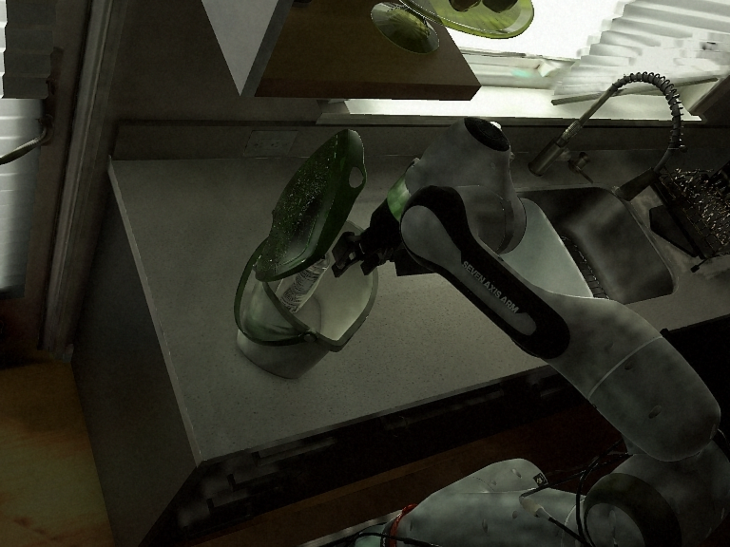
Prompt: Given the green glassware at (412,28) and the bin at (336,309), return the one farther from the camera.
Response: The bin.

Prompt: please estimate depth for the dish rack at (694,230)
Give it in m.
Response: 2.11 m.

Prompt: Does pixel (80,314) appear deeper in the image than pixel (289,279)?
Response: Yes.

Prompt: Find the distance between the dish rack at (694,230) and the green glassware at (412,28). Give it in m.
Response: 1.44 m.

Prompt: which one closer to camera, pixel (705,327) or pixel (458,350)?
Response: Pixel (458,350).

